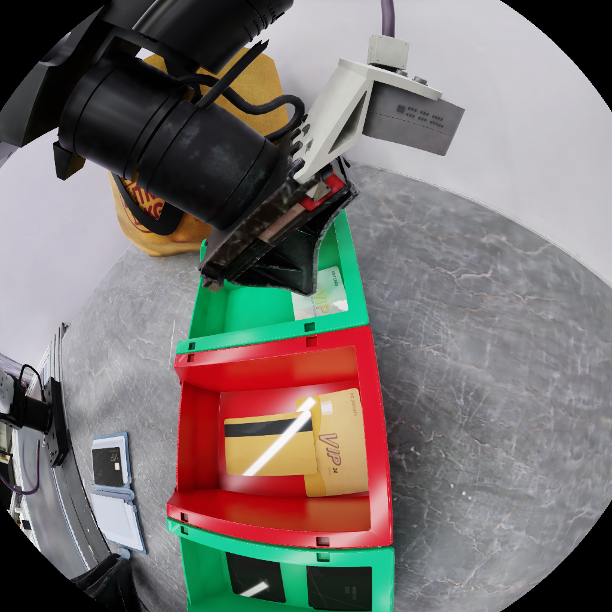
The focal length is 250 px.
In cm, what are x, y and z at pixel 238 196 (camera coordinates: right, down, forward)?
(-3.0, -4.9, 10.2)

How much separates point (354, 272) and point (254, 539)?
6.77 inches

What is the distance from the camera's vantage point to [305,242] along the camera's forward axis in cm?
15.8

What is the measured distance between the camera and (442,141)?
0.074 meters

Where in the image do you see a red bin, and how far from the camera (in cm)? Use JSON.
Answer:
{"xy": [276, 382], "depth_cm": 19.5}

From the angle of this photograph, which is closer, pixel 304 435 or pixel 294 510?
pixel 294 510

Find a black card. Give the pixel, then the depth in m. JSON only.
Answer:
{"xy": [108, 464], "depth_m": 0.208}

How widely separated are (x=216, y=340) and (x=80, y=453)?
15.25 inches

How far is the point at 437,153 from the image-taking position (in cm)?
7.8

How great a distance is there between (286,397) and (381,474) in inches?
4.83

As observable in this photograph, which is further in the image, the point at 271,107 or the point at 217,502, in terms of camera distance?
the point at 217,502

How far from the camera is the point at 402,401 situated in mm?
180

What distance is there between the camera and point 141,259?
0.421m

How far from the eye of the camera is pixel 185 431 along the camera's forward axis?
0.581 ft

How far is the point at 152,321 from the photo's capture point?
1.040ft

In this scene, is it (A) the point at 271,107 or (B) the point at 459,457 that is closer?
(A) the point at 271,107

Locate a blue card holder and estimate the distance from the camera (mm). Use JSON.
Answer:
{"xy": [122, 516], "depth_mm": 162}

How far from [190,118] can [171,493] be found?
313 millimetres

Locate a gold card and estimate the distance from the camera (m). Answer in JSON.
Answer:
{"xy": [293, 453], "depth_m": 0.178}

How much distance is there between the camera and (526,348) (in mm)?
160

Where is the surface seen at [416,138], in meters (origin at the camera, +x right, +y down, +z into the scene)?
(0.042, -0.064, 0.074)
